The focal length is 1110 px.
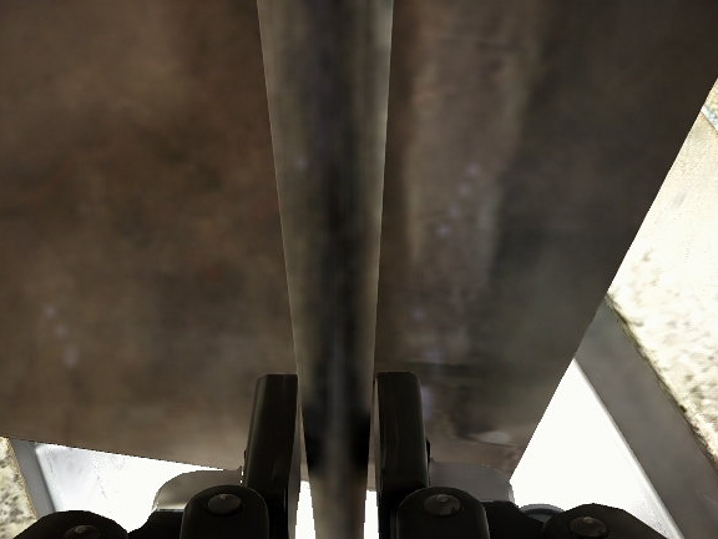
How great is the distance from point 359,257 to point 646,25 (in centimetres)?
4.0

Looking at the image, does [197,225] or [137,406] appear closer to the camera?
[197,225]

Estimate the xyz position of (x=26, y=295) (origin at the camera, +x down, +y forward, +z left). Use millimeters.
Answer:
(5, 213, 64)

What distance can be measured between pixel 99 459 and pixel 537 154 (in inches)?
38.56

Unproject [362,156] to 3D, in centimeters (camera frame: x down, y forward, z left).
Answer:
(-1.0, 9.8, 0.0)

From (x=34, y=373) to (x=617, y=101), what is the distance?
0.17m

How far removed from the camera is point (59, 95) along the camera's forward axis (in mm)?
149

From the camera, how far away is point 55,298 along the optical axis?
8.37 inches

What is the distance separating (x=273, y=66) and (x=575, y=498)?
1016 millimetres

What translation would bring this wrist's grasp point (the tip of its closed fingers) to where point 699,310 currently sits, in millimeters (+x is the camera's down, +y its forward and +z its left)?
(9, 782, -301)

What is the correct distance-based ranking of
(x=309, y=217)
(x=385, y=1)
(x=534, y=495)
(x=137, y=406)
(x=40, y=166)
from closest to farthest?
(x=385, y=1), (x=309, y=217), (x=40, y=166), (x=137, y=406), (x=534, y=495)

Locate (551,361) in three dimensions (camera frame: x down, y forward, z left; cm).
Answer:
(1.7, 20.6, -3.5)

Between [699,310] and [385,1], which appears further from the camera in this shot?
[699,310]

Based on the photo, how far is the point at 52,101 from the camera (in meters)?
0.15

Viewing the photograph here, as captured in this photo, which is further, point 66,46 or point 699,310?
point 699,310

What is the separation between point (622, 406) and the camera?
1054 mm

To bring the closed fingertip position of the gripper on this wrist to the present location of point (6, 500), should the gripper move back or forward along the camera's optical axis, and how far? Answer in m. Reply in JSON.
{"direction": "forward", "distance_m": 0.691}

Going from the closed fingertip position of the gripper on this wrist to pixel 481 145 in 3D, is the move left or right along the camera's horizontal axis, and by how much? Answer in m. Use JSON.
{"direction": "right", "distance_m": 0.020}

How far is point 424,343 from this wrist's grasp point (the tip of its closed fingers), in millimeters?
24

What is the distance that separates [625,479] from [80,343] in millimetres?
905

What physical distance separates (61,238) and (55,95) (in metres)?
0.04

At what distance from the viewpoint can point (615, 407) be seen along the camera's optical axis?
1070 mm

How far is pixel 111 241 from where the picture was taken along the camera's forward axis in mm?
187

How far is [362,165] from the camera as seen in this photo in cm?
9.9

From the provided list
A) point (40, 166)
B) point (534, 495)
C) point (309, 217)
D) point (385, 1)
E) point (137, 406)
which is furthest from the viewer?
point (534, 495)

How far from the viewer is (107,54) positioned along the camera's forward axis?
139mm

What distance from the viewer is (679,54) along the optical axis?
0.12 meters
